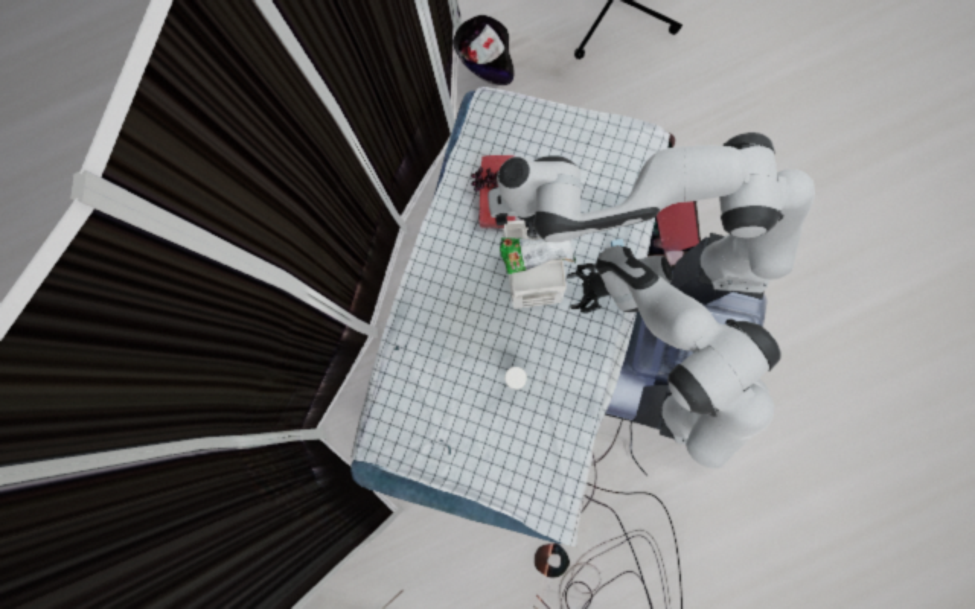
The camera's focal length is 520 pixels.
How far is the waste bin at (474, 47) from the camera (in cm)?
232.1
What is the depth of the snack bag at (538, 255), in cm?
143.2
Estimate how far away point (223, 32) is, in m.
0.935
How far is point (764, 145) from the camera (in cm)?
105.3
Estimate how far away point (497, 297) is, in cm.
170.7
